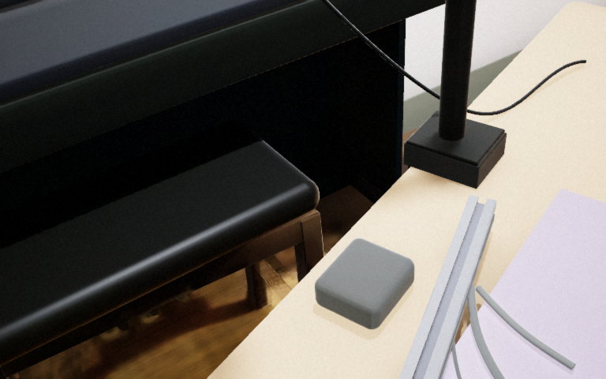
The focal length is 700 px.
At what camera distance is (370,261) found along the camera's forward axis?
59.0 centimetres

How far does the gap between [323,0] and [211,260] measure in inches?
22.00

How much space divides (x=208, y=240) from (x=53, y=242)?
24.1 centimetres

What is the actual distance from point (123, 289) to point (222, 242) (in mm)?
166

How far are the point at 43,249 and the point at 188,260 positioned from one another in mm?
226

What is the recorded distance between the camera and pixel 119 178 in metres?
1.200

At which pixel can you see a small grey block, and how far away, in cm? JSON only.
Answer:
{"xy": [353, 291], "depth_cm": 56.5}

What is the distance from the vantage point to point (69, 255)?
105.3cm

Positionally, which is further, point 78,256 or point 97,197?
point 97,197

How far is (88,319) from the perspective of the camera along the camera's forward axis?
100.3 centimetres

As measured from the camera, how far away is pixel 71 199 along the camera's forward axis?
1.163 metres

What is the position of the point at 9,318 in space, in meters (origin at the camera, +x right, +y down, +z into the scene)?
(-0.403, 0.177, 0.959)

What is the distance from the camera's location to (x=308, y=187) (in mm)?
1154

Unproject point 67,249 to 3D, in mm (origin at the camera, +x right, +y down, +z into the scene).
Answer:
(-359, 92, 1063)

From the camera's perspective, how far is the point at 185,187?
1.167 m

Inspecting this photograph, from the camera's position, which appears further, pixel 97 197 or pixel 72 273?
pixel 97 197

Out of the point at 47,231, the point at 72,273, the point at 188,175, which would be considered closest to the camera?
the point at 72,273

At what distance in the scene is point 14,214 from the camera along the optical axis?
114.1 centimetres
